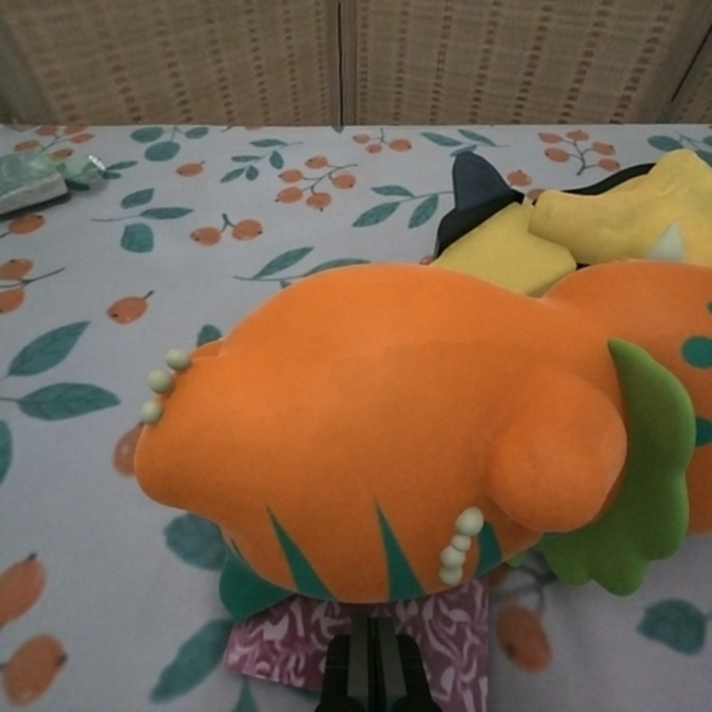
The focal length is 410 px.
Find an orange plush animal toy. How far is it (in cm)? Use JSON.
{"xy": [310, 397], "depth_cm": 8.9}
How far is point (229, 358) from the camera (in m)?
0.102
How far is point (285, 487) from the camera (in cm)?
8.6
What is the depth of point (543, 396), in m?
0.093
